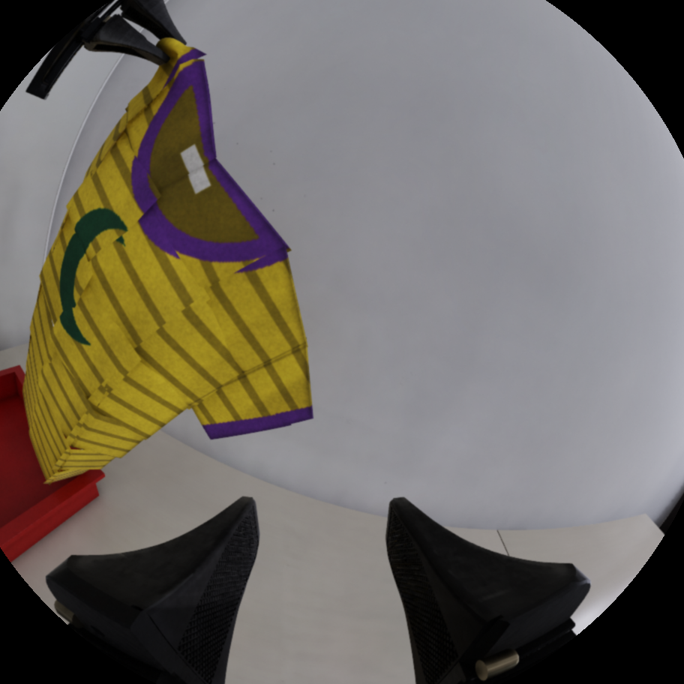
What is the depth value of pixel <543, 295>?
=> Approx. 14.7 inches
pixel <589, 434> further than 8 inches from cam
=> Yes
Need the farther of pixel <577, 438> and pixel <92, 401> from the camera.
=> Pixel <577, 438>
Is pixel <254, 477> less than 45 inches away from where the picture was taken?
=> Yes
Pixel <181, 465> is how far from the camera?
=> Approx. 16.6 inches
